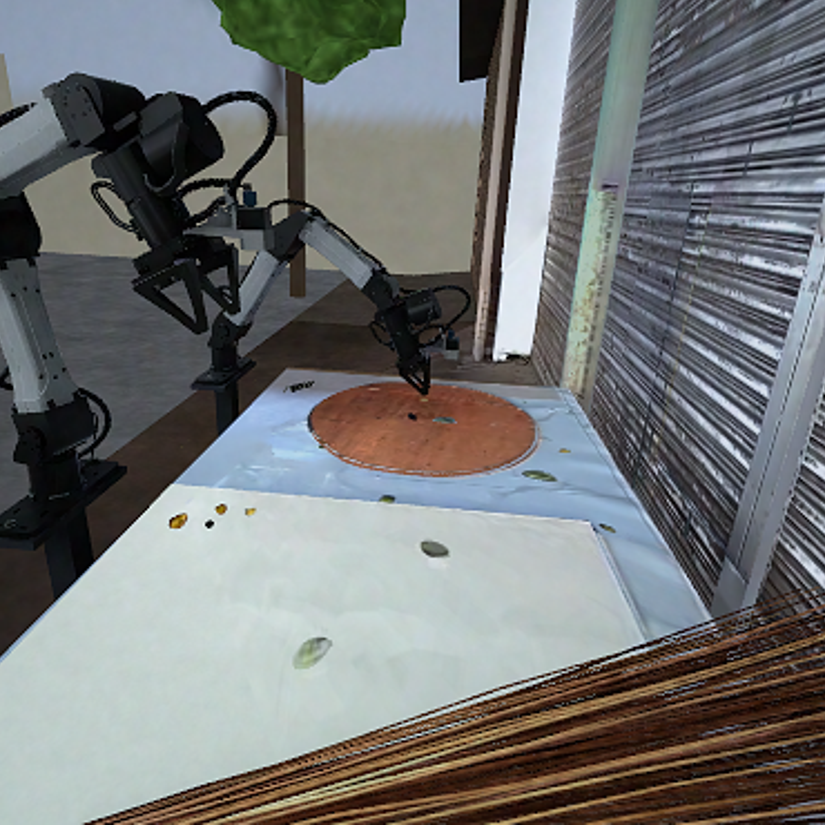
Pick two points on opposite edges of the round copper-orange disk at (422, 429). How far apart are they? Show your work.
Real size ≈ 46.1 cm
Endpoints: (310, 422), (534, 437)
Size in the image = sqrt((534 - 310)^2 + (437 - 422)^2) = 225 px
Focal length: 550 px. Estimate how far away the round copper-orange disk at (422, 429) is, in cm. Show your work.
Distance from the camera = focal length * real size / size in the image = 550 * 46.1 / 225 = 112.7 cm
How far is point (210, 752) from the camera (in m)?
0.461
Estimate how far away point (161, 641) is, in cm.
57.0
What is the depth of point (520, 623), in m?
0.619
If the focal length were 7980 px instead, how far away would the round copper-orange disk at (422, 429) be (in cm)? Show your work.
Distance from the camera = focal length * real size / size in the image = 7980 * 46.1 / 225 = 1635.0 cm
